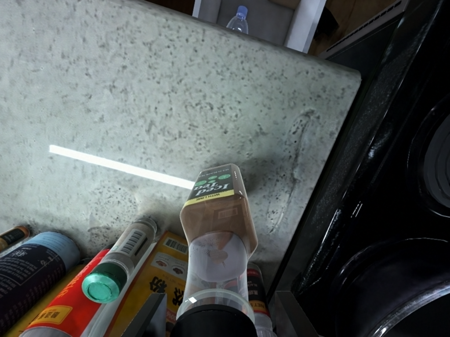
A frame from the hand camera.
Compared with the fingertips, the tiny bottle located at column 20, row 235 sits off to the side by 13.0 inches left.
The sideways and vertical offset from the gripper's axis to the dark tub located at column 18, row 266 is 10.8 inches left and 1.5 inches down.
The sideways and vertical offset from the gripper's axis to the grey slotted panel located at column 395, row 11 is 8.4 inches right and 11.2 inches up.
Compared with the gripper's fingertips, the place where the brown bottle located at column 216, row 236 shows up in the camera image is higher.
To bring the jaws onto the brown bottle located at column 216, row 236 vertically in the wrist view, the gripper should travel 1.2 inches up.
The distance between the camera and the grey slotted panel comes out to 8.7 inches.
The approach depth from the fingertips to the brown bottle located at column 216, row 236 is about 1.0 inches.
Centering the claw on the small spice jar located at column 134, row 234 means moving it 4.9 inches left and 0.0 inches up.
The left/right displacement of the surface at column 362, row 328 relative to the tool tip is 6.1 inches right.
